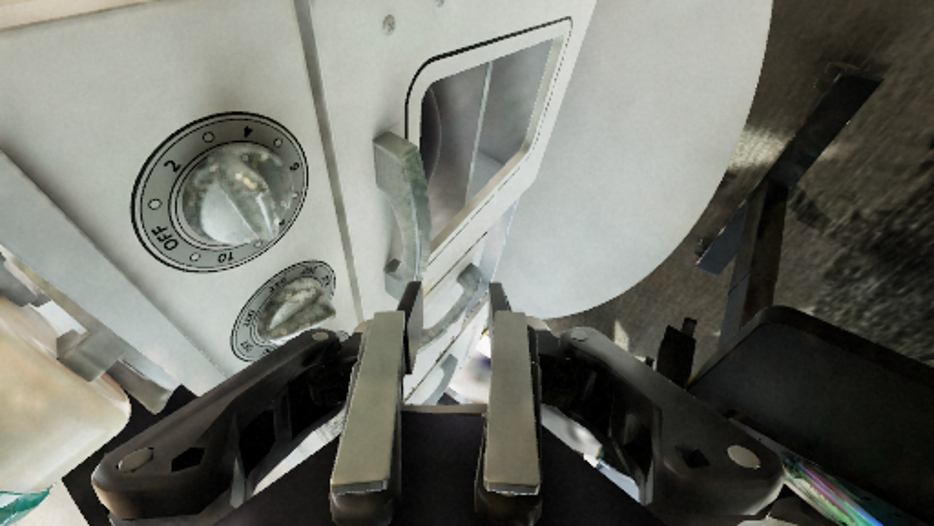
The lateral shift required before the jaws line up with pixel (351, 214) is 2.0 inches to the left.
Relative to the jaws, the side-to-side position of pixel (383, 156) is 1.3 inches to the left.
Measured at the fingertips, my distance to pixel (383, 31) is 4.4 inches.
